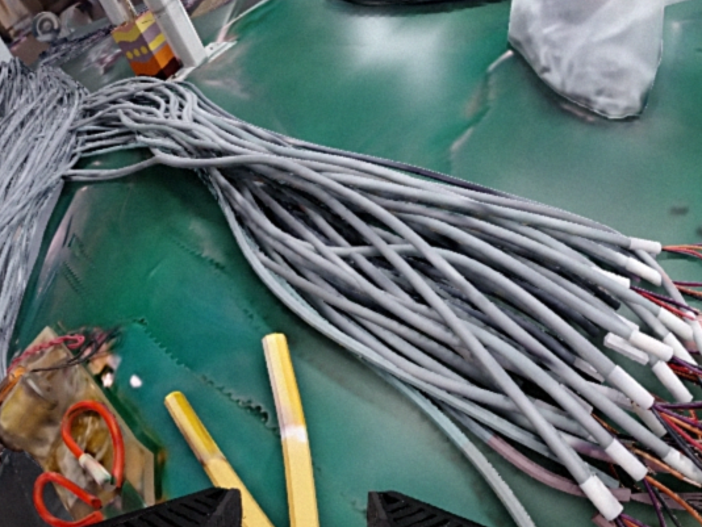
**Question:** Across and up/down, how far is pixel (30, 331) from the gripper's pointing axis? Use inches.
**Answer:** left: 11.7 inches, then down: 2.1 inches

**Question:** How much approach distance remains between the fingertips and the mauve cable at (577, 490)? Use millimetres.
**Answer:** 61 millimetres

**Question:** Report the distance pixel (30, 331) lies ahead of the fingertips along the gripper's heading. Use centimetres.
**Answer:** 25.7 centimetres

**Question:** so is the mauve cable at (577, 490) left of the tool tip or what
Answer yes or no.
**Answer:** no

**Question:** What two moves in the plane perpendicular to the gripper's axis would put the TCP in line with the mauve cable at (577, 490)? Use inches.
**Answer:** right: 4.7 inches, then down: 2.5 inches

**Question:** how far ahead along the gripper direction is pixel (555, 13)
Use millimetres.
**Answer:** 235 millimetres

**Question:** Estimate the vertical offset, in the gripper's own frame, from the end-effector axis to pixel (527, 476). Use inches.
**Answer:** down: 2.5 inches

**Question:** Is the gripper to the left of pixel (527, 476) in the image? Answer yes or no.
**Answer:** yes

